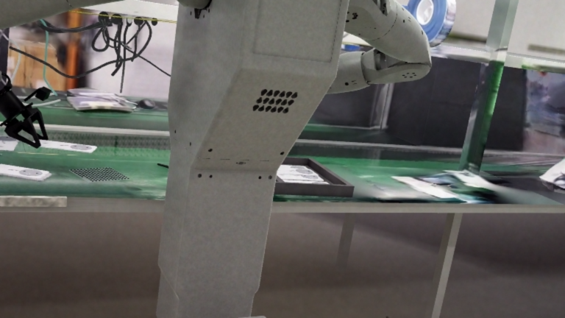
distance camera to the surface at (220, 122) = 1.14 meters
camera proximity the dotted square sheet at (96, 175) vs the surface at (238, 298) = the surface at (238, 298)
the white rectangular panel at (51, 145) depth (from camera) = 1.68 meters
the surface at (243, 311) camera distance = 1.38 meters
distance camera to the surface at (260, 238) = 1.35 meters
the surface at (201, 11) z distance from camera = 1.22 meters
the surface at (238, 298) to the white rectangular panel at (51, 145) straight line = 0.68 meters
